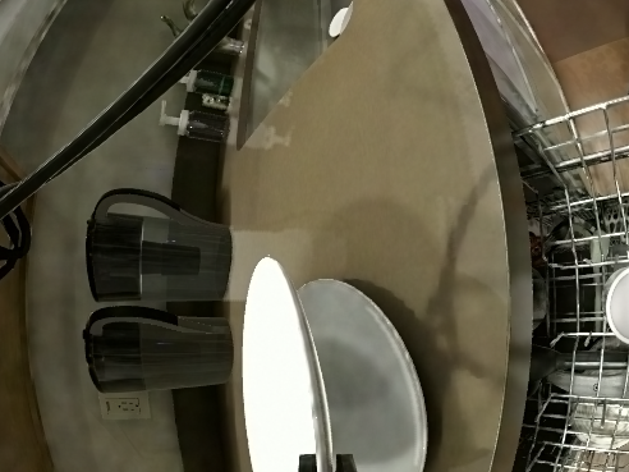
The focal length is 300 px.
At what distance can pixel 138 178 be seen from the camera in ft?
1.969

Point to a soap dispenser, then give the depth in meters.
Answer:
[201, 128], 0.608 meters

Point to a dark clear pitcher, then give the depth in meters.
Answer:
[128, 262], 0.421 meters

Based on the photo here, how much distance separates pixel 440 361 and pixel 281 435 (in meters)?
0.108

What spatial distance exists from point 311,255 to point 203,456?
0.633 meters

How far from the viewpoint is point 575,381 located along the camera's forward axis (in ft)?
0.915

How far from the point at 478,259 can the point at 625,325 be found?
246mm

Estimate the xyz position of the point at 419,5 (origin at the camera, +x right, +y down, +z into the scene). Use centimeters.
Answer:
(8.0, -17.9, 17.4)

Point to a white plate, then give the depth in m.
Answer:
(297, 384), 0.139 m

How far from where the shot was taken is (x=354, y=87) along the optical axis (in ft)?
0.792

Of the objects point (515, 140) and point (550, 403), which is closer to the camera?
point (515, 140)

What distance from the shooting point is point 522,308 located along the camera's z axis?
5.02 inches

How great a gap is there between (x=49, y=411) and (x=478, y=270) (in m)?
0.799

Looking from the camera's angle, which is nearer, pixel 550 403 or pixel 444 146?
pixel 444 146

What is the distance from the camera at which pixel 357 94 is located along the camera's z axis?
238mm

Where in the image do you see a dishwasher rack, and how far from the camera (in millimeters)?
[565, 380], 294 millimeters

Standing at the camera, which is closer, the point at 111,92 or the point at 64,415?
the point at 64,415

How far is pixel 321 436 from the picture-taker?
8.2 cm

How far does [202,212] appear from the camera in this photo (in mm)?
664

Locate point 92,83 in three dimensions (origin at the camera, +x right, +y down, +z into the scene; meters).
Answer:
(-0.558, -0.403, 0.552)

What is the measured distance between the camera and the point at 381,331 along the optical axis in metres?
0.172
